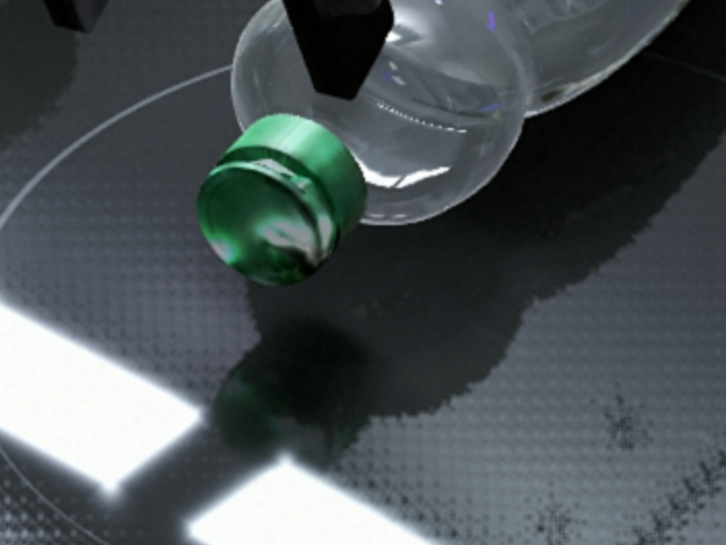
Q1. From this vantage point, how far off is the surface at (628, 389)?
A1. Approx. 0.658m.

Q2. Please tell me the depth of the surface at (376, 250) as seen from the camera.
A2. Approx. 0.699m.

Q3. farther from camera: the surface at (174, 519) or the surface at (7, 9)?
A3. The surface at (7, 9).

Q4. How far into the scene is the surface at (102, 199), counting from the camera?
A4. Approx. 0.718m.

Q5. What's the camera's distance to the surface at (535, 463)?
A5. Approx. 0.640m.

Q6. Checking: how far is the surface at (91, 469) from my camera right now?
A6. Approx. 0.644m.

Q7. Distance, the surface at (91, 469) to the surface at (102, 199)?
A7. Approx. 0.093m.

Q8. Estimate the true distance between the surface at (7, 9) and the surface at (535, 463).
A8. Approx. 0.213m.

